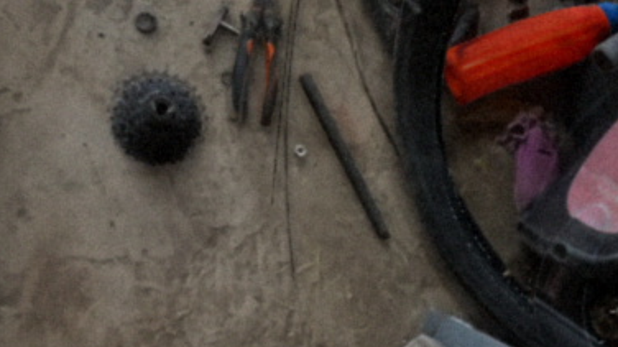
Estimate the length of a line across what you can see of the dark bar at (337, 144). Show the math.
True size ≈ 22.4 cm
Endpoints: (302, 74), (386, 238)
Size in pixels = √((386 - 302)² + (238 - 74)²) = 184 px
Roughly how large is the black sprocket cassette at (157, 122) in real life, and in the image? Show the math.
True size ≈ 9.8 cm
Endpoints: (113, 115), (200, 129)
Size in pixels = √((200 - 113)² + (129 - 115)²) = 88 px
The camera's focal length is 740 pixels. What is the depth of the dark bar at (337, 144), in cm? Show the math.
Depth = focal length × true size / size in pixels = 740 × 22.4 / 184 = 90.1 cm
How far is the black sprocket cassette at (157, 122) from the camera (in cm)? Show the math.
Depth = focal length × true size / size in pixels = 740 × 9.8 / 88 = 82.4 cm
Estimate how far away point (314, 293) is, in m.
0.890
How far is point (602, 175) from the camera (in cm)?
89.6
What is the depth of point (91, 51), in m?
0.850
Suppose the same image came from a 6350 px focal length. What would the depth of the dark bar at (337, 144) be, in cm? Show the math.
Depth = focal length × true size / size in pixels = 6350 × 22.4 / 184 = 773.0 cm
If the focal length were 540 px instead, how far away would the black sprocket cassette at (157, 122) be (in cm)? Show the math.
Depth = focal length × true size / size in pixels = 540 × 9.8 / 88 = 60.1 cm
